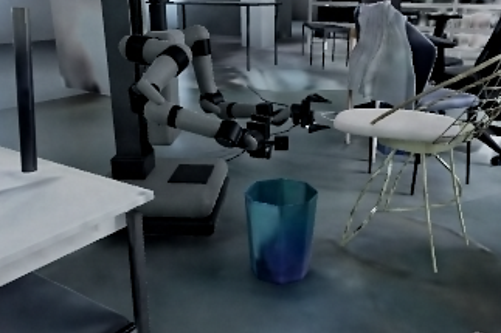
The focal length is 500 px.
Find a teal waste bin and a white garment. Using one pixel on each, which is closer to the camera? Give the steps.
Teal waste bin: pixel (278, 234), depth ≈ 152.7 cm
White garment: pixel (383, 75), depth ≈ 209.9 cm
Compare the depths: 152.7 < 209.9
Closer: teal waste bin
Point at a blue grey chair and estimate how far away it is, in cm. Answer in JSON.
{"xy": [416, 39], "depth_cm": 200.6}
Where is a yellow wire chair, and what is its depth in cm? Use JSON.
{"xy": [422, 147], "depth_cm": 156.3}
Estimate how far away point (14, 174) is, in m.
1.250
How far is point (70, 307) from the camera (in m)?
1.275
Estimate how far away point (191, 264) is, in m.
1.721
